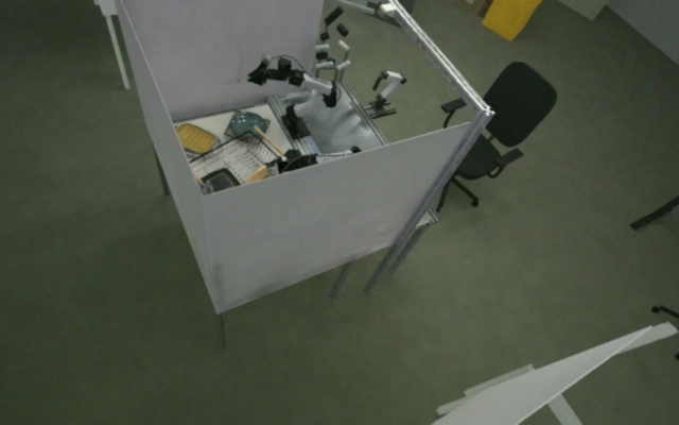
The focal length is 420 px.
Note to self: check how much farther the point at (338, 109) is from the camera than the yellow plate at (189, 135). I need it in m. 0.40 meters
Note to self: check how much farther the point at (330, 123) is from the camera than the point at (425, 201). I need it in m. 0.73 meters
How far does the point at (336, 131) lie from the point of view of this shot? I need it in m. 2.69 meters
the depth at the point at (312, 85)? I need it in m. 2.32 meters
